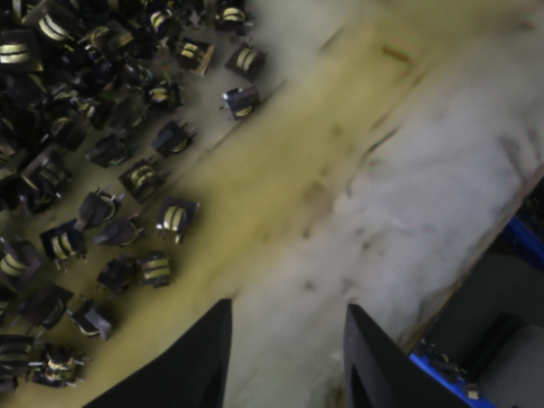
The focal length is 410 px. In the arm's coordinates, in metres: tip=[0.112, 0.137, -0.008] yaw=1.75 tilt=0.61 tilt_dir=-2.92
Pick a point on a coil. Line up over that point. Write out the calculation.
Coil: at (239, 106)
Going straight down, the gripper lands at: (293, 299)
Offset right in the picture ≈ -0.027 m
Offset up in the picture ≈ 0.082 m
Picture right, in the arm's axes = (cos(yaw), sin(yaw)) = (cos(1.75), sin(1.75)) = (-0.178, 0.984)
Picture up, in the arm's axes = (-sin(yaw), cos(yaw)) = (-0.984, -0.178)
Move = offset right · picture right + offset up · picture up = -0.027 · (-0.178, 0.984) + 0.082 · (-0.984, -0.178) = (-0.076, -0.041) m
Target = tip + move = (0.112, 0.137) + (-0.076, -0.041) = (0.036, 0.096) m
Length of the move = √((-0.076)² + (-0.041)²) = 0.086 m
Lined up before moving (within 0.02 m)? 0.086 ≥ 0.02, so no
